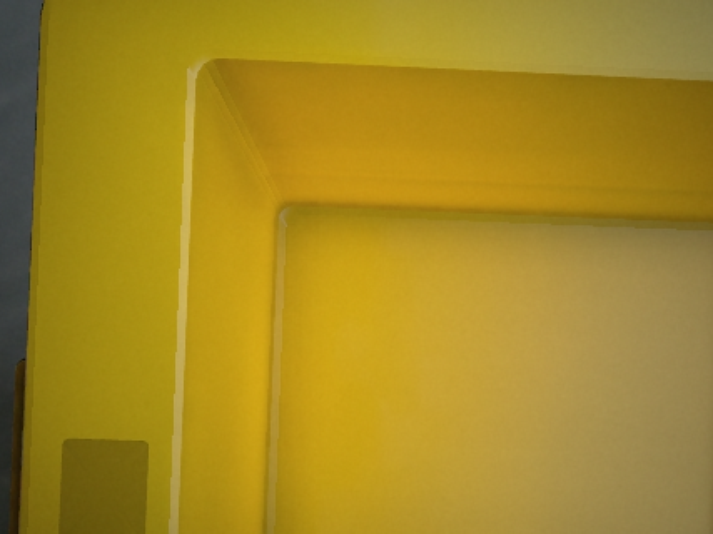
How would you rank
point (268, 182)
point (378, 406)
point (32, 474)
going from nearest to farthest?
point (32, 474), point (268, 182), point (378, 406)

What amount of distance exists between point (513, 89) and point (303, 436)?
3.21 inches

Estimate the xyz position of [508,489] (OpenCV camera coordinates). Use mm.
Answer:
(21, 31, 141)

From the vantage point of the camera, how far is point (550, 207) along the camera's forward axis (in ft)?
0.444

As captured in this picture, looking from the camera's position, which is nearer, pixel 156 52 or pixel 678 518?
pixel 156 52

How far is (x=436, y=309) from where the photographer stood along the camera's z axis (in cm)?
14.1

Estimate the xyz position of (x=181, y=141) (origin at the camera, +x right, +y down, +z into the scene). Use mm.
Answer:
(-11, -8, 64)

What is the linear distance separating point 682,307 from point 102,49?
0.103 m

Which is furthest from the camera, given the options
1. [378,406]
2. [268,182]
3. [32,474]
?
[378,406]

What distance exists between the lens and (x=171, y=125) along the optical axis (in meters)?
0.064

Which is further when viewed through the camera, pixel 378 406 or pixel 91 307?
pixel 378 406

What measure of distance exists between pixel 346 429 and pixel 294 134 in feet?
0.205

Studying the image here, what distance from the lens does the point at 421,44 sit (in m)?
0.064

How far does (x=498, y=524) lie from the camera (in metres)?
0.141

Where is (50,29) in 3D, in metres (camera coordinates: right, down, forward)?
(-0.019, -0.015, 0.063)

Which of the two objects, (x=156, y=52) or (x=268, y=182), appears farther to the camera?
(x=268, y=182)

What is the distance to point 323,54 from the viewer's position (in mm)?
64

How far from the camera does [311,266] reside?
14.0 cm

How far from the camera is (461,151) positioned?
9.4 cm

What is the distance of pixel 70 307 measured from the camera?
0.207 feet

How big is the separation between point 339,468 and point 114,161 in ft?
0.280

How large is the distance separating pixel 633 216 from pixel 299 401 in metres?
0.053
